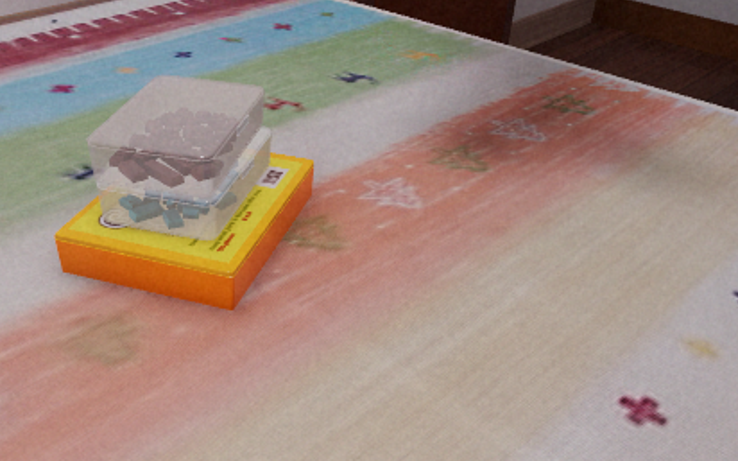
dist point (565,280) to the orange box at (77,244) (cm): 25
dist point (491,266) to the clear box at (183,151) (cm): 18
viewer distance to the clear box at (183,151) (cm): 37
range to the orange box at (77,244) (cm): 39
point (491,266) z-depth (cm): 44
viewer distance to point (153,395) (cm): 33
